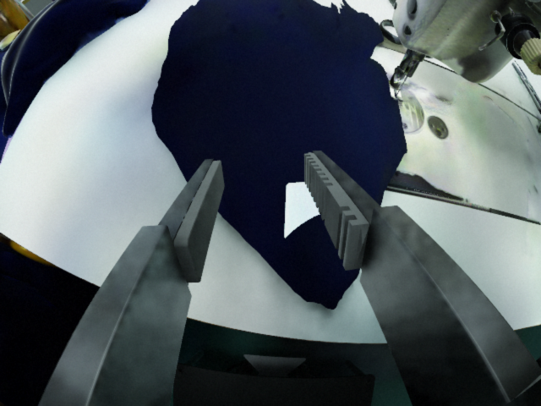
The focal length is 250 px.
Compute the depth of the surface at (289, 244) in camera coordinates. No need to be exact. About 0.14m.
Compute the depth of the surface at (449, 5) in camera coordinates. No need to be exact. About 0.07m.
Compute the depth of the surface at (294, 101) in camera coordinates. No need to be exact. About 0.18m.
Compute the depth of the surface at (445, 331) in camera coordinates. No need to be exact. About 0.02m.
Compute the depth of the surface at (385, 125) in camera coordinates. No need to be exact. About 0.17m.
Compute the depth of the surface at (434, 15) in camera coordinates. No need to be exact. About 0.09m.
